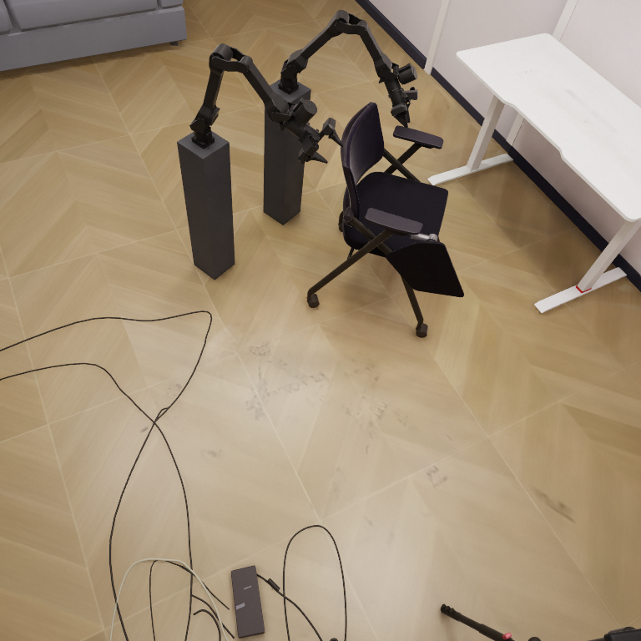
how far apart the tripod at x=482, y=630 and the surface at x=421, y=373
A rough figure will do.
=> approximately 1.1 metres
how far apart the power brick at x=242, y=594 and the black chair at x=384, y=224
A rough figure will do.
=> approximately 1.4 metres
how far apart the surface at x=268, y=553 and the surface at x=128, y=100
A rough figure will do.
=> approximately 2.8 metres
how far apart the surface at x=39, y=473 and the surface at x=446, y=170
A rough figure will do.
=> approximately 2.6 metres
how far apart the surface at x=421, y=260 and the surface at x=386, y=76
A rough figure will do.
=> approximately 0.8 metres
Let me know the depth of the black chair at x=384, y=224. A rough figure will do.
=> approximately 2.1 metres
